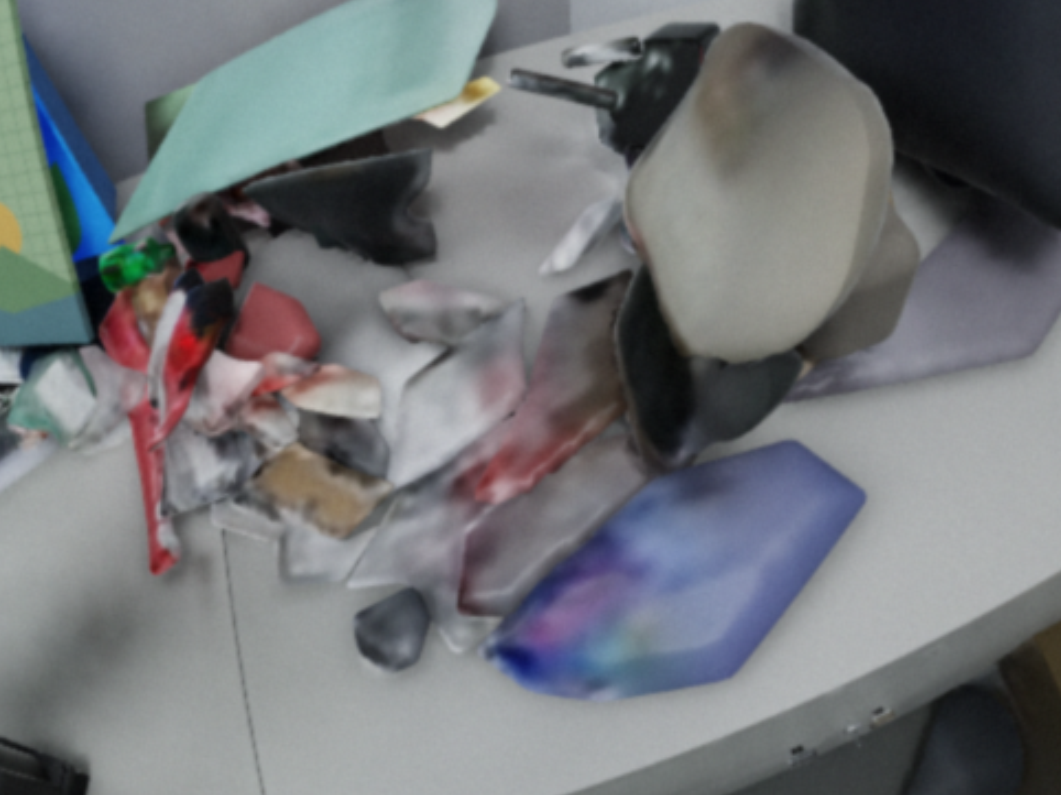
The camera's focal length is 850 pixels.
[INFO] the purple packet at 621,597 distance from lens: 42.4cm.
[INFO] approx. length of the purple packet at 621,597: 18.8cm.
